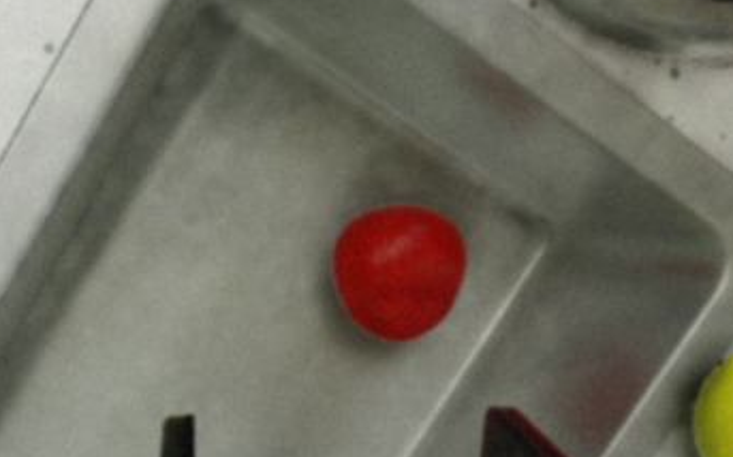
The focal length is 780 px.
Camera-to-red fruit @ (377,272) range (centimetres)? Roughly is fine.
23 cm
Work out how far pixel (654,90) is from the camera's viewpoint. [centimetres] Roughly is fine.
21 cm
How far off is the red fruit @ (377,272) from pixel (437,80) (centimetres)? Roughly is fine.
6 cm
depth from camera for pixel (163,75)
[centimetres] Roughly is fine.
23 cm
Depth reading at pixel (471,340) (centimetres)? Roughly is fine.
28 cm
